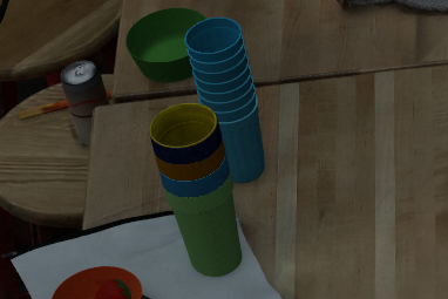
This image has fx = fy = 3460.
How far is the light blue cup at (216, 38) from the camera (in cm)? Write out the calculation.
True size ≈ 7.8 cm
Endpoints: (186, 46), (242, 32)
Apparent size = sqrt((242 - 186)^2 + (46 - 32)^2) = 58 px
Depth = focal length * true size / apparent size = 3460 * 7.8 / 58 = 465.3 cm
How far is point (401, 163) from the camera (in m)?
4.60
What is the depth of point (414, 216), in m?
4.52
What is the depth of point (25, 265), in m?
4.57
